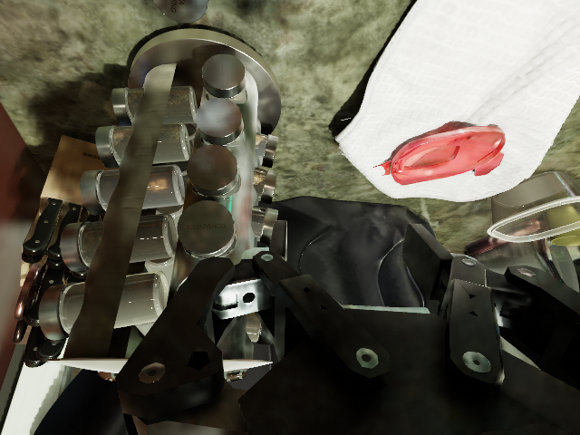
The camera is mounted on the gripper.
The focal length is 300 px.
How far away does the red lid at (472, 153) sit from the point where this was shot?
Somewhere near 52.1 cm.

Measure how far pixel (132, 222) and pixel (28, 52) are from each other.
28.1 cm or so.

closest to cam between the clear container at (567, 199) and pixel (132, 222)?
Pixel (132, 222).

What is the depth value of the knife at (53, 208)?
Roughly 40.1 cm from the viewpoint.

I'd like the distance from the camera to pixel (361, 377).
6.6 cm, roughly.

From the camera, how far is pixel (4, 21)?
31.4 cm.

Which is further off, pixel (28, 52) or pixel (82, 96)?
I'd go with pixel (82, 96).

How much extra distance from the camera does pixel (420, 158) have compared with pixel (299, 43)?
17.8 cm, approximately.

